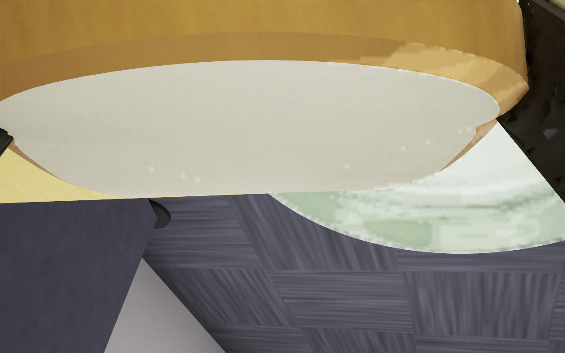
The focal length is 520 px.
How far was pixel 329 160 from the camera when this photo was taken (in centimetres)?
12.4

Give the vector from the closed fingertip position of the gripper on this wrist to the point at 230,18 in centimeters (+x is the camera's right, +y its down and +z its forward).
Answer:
(-0.2, 0.1, -2.9)

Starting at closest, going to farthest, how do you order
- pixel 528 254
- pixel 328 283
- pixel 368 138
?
1. pixel 368 138
2. pixel 528 254
3. pixel 328 283

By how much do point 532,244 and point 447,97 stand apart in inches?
8.64

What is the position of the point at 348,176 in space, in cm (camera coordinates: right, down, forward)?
(1.8, 0.0, 14.0)

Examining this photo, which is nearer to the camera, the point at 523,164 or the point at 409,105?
the point at 409,105

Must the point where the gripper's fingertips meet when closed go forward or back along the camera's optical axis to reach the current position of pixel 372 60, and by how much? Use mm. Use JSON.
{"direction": "back", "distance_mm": 22}

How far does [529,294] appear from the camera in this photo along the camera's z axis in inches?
69.75

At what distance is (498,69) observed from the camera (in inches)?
2.95

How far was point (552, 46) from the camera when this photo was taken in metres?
0.076

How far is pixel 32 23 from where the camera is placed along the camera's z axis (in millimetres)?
66

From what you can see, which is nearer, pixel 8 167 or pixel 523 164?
pixel 523 164

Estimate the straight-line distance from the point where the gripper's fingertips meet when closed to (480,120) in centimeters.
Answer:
4.1

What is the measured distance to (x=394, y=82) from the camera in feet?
0.247

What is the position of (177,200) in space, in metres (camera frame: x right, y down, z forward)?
(-0.344, 0.078, 1.711)

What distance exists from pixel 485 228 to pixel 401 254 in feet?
4.866

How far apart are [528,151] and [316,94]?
3.6 centimetres

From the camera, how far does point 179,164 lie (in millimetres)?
121

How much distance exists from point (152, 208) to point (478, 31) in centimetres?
173.4

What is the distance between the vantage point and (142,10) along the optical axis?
0.062 metres

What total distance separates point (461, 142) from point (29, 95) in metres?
0.079

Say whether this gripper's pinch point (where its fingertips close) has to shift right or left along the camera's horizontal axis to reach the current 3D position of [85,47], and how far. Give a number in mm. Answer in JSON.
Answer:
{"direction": "left", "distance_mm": 20}

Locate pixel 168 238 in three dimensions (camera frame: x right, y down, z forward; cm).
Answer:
(-41.8, 22.8, 191.8)

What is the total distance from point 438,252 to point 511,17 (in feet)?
0.750

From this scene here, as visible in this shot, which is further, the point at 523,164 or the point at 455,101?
the point at 523,164

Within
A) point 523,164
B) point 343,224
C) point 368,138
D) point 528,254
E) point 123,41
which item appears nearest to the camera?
point 123,41

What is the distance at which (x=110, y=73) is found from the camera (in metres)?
0.068
